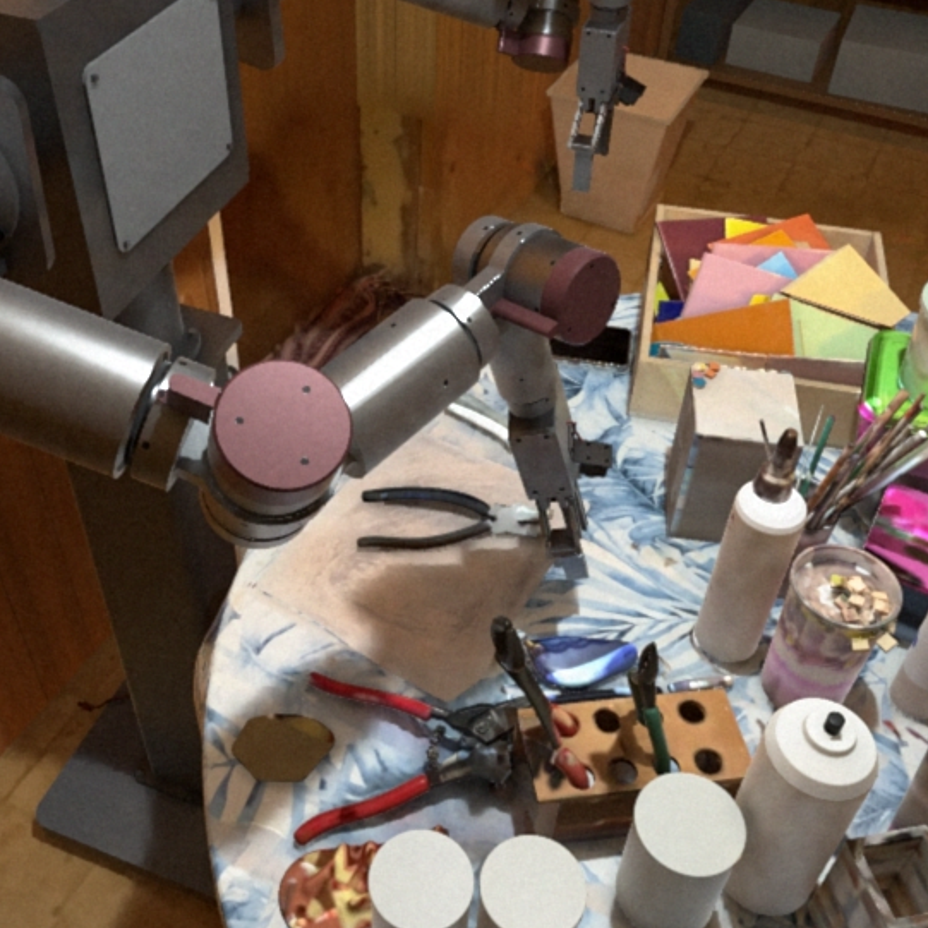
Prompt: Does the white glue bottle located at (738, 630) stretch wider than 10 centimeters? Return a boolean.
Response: False

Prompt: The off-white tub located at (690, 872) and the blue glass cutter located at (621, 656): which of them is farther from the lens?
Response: The blue glass cutter

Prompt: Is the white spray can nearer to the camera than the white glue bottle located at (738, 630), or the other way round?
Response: The white spray can

